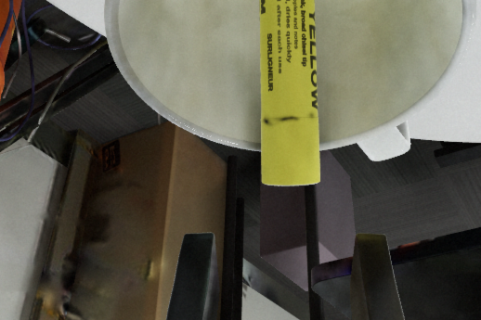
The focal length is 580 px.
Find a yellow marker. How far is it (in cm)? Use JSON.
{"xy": [287, 140], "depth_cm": 17.1}
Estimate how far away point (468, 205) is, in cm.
187.6
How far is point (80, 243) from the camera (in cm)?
140.3
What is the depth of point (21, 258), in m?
1.292
